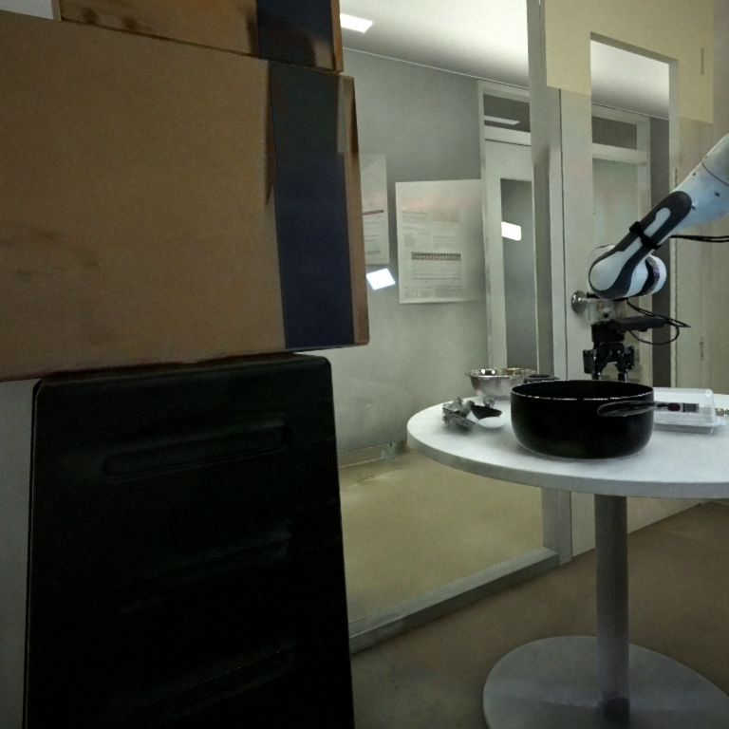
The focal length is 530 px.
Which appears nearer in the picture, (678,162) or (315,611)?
(315,611)

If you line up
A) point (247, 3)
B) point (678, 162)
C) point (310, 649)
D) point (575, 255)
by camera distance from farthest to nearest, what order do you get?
point (678, 162)
point (575, 255)
point (310, 649)
point (247, 3)

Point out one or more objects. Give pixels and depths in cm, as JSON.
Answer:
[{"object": "large black pot", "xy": [569, 424], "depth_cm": 87.2}, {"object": "translucent plastic tray", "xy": [671, 428], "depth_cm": 104.2}]

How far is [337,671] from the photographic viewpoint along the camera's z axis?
107.3 cm

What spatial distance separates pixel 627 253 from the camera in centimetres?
110.5

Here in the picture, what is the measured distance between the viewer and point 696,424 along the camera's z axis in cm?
100.9

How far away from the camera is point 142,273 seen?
879 millimetres

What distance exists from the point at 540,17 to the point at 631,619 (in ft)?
6.625

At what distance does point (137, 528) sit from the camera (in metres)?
0.862

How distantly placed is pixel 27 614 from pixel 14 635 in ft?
0.679

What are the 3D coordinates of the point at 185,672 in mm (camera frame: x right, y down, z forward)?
(-310, 533, 916)

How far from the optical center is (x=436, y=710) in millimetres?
1324

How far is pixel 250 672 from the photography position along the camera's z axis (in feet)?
3.243

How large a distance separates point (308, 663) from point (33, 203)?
0.949 m

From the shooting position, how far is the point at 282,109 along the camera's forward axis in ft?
3.228

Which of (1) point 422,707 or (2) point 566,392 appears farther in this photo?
(1) point 422,707

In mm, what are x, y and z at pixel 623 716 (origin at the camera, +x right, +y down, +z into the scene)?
(594, 807, 1214)

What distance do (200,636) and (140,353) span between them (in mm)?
504
